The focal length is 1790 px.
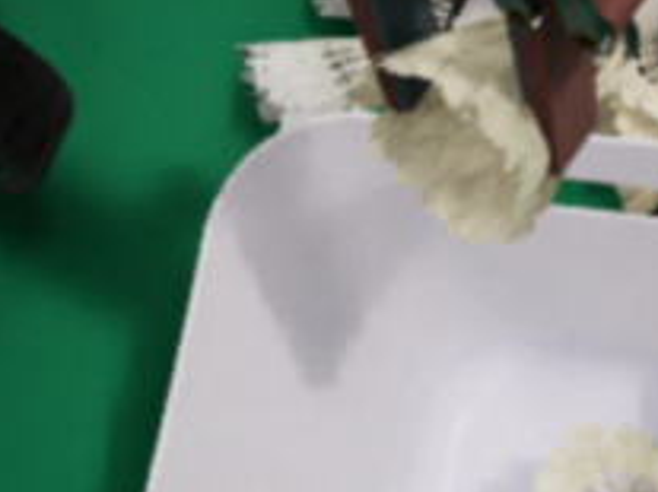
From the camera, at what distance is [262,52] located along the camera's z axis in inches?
32.64

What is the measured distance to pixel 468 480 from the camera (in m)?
0.773

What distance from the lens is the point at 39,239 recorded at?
88.5cm

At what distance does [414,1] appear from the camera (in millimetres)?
468

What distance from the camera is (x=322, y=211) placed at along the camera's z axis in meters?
0.671

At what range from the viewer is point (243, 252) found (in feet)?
2.130

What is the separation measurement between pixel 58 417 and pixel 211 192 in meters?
0.130

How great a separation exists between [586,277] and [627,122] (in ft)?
0.297

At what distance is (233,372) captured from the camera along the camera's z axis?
645mm

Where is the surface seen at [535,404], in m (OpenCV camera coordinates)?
(0.090, 0.069, 0.776)

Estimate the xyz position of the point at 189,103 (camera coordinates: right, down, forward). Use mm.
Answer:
(-68, -70, 886)

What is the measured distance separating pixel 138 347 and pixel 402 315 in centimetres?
16.6

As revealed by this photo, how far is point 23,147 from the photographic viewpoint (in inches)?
30.79

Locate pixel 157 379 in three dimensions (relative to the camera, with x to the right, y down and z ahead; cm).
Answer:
(-8.0, 6.2, 83.9)

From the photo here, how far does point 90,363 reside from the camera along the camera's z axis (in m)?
0.853
